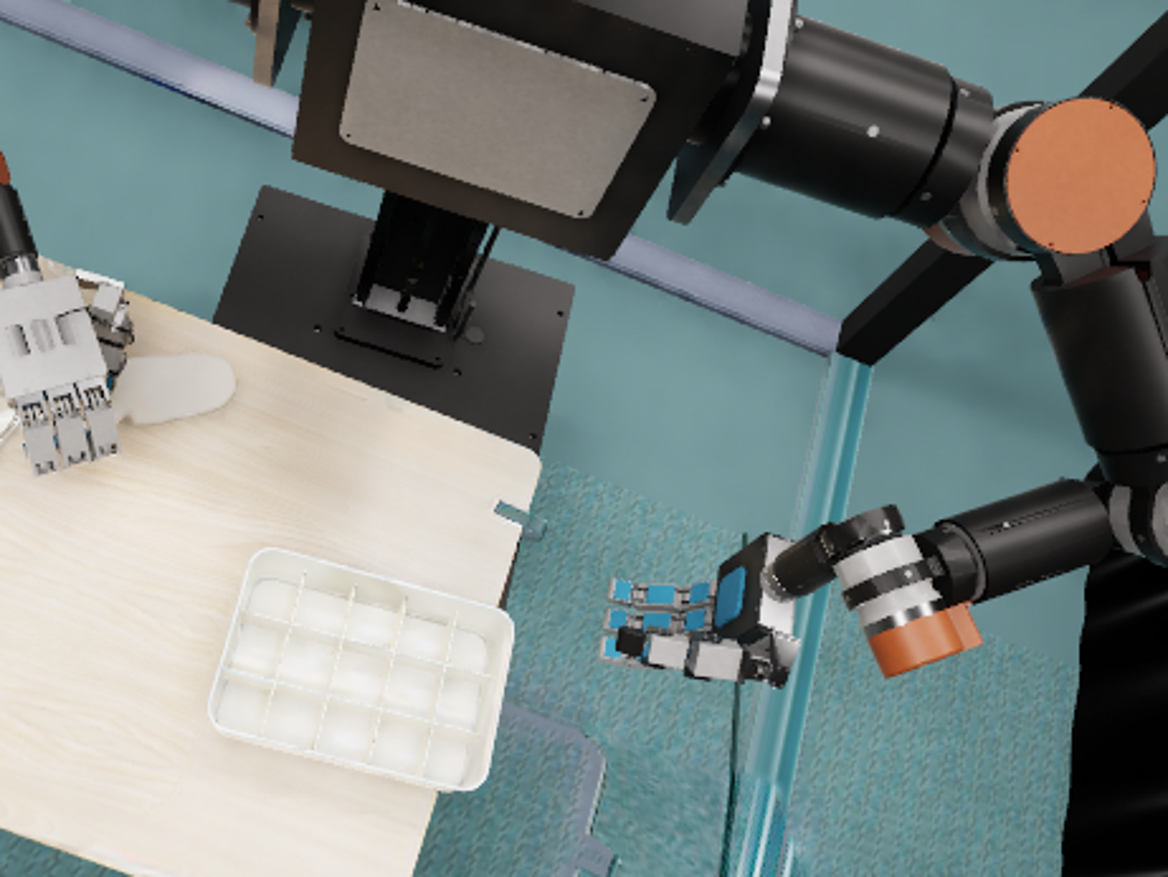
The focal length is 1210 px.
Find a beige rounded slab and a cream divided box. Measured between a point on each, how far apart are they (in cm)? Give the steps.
Beige rounded slab: pixel (160, 404), depth ≈ 138.9 cm
Cream divided box: pixel (292, 678), depth ≈ 130.7 cm
Difference across the image ≈ 34.0 cm
Depth difference = 138.9 - 130.7 = 8.2 cm
Straight-line distance = √(difference across the image² + depth difference²) = √(34.0² + 8.2²) = 35.0 cm
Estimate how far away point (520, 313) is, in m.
1.880
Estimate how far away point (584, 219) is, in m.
1.065
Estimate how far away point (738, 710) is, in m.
2.092
